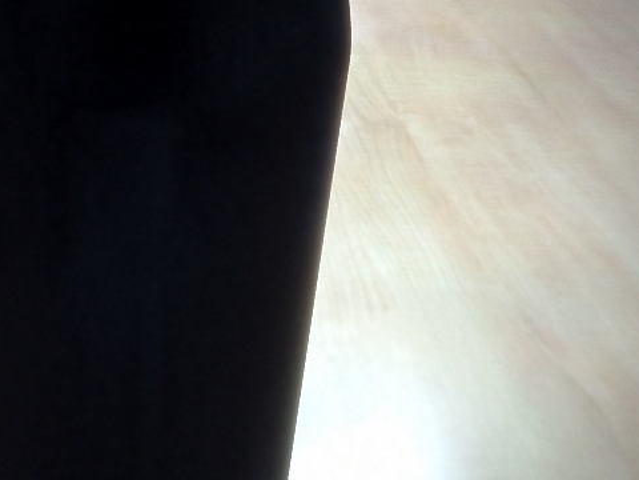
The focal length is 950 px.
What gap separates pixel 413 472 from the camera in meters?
0.301

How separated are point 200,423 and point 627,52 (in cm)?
62.8

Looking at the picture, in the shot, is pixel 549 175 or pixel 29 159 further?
pixel 549 175

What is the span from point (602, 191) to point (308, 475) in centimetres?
26.8

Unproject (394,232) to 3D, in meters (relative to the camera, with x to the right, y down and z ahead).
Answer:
(0.034, -0.003, 0.430)

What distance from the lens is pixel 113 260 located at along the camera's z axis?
12.5 centimetres

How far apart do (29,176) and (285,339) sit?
0.050m

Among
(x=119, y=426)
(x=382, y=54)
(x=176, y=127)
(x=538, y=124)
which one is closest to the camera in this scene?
(x=176, y=127)

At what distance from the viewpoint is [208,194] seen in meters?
0.124

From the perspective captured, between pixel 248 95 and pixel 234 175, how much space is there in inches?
0.44

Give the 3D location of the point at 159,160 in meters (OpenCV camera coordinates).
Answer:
(-0.020, -0.010, 0.119)

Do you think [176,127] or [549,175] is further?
[549,175]

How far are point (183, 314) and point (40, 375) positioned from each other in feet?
0.075

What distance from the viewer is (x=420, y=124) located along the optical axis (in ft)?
1.766

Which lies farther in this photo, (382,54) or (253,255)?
(382,54)

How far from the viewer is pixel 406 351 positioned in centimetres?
35.5

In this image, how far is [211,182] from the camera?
0.123 meters

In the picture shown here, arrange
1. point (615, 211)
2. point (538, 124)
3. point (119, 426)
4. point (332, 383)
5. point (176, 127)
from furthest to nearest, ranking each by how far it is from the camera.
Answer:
point (538, 124) → point (615, 211) → point (332, 383) → point (119, 426) → point (176, 127)

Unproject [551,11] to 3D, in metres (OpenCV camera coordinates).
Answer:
(0.187, -0.184, 0.767)

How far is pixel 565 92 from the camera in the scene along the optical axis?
24.07 inches

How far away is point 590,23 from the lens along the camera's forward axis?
0.752m

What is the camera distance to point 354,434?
1.027ft
